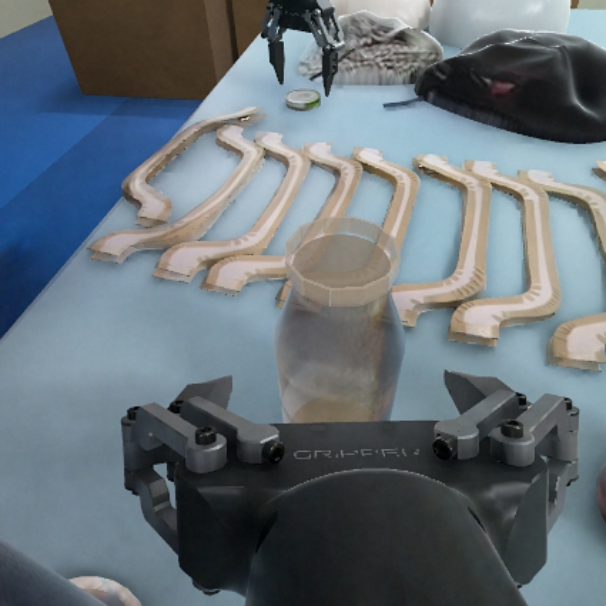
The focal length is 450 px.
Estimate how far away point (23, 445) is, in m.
0.290
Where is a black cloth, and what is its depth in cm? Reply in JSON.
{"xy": [553, 101], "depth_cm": 57.2}
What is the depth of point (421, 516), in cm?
7.3
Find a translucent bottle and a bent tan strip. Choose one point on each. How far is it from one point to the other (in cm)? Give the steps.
Translucent bottle: at (341, 362), depth ≈ 18.8 cm
Bent tan strip: at (474, 284), depth ≈ 37.5 cm
Difference across the image ≈ 12.7 cm
Depth difference = 37.5 − 18.8 = 18.7 cm
Total distance = √(difference across the image² + depth difference²) = √(12.7² + 18.7²) = 22.6 cm
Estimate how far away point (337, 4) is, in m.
0.955
